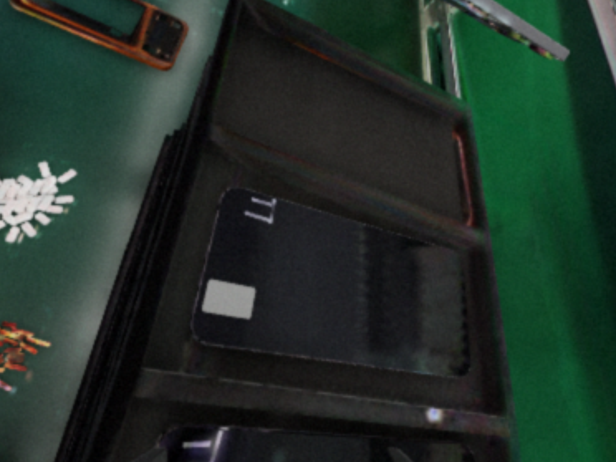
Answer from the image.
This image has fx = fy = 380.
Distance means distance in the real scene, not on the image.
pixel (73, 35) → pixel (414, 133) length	38.1cm.
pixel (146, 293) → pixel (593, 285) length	47.6cm.
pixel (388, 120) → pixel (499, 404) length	18.8cm.
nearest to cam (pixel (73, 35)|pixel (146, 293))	Pixel (146, 293).
